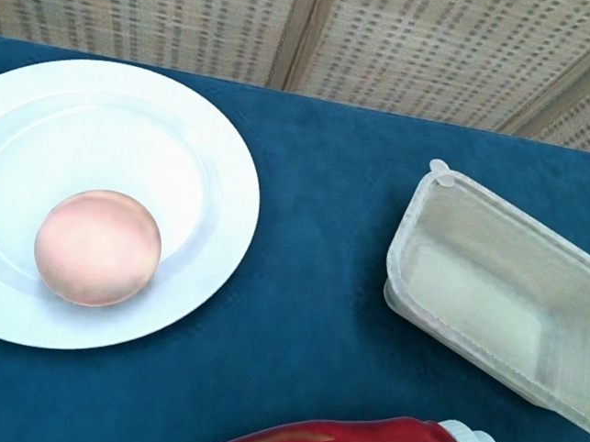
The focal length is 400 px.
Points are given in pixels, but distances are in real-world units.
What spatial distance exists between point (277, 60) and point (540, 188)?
440 millimetres

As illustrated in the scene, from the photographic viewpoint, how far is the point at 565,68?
0.707 metres

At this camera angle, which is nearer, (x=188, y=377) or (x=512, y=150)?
(x=188, y=377)

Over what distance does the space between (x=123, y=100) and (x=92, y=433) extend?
0.707 ft

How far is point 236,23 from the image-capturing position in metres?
0.596

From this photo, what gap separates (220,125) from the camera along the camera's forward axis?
298mm

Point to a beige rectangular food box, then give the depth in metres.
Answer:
(579,350), 0.300 metres

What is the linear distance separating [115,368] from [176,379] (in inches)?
1.34

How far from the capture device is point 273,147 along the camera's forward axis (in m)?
0.329

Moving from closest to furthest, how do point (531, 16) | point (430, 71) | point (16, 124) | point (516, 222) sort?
point (16, 124) → point (516, 222) → point (531, 16) → point (430, 71)

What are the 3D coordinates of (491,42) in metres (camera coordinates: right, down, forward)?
(0.321, -0.292, 0.655)

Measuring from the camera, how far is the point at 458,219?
316 millimetres

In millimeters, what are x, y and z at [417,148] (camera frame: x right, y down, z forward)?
(116, -70, 382)

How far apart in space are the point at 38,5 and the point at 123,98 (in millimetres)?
405

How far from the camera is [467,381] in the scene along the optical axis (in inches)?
11.26

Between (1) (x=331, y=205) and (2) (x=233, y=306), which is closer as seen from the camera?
(2) (x=233, y=306)

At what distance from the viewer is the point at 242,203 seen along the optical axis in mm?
274

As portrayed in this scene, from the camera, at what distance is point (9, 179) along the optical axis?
24.4cm
